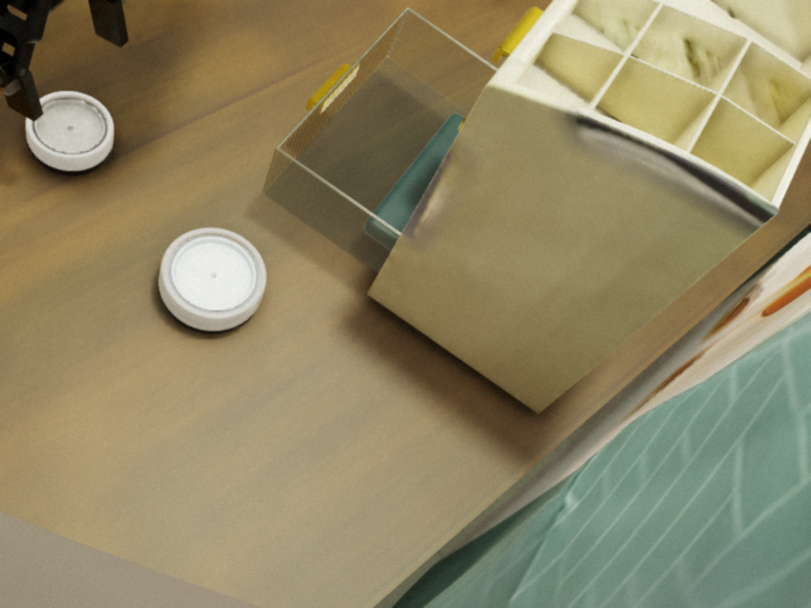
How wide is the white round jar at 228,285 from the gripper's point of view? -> 7.0 cm
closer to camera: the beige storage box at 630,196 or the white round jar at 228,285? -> the beige storage box
